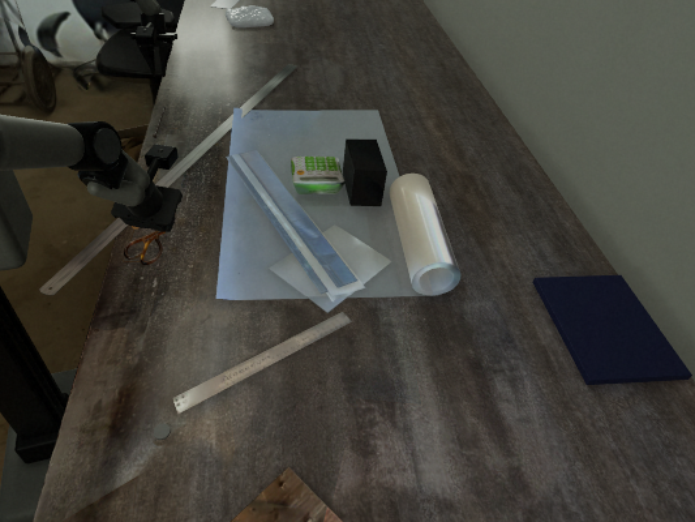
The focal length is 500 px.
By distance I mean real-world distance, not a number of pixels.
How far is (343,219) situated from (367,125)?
1.288 ft

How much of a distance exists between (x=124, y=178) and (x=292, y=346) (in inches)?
14.30

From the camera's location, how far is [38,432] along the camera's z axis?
1336mm

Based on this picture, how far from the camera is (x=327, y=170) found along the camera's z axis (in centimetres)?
110.7

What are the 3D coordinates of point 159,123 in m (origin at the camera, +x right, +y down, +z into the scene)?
(-0.468, -0.343, 1.230)

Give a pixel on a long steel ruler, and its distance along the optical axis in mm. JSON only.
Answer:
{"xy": [115, 229], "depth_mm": 949}

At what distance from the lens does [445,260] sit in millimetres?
849

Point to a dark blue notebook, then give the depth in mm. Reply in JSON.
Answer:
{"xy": [608, 316], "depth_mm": 886}

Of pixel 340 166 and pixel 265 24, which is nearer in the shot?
pixel 340 166

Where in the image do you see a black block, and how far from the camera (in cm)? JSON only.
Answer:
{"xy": [363, 171], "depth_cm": 100.3}

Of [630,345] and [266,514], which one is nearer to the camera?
[266,514]

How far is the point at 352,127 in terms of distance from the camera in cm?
130.1

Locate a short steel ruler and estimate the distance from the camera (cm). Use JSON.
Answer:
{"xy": [322, 332], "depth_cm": 81.9}

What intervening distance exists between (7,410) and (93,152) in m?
0.958

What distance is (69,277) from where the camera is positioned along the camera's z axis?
0.852m

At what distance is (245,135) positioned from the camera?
122.9cm

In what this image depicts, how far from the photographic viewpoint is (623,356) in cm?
82.5

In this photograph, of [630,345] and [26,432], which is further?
[26,432]

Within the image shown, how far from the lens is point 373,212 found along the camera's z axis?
1.056 m

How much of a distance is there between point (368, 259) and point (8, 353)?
2.797 ft

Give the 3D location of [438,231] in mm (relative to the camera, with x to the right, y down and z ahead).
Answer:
(161, -53, 904)

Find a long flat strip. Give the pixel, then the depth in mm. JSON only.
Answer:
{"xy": [261, 174], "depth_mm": 1109}
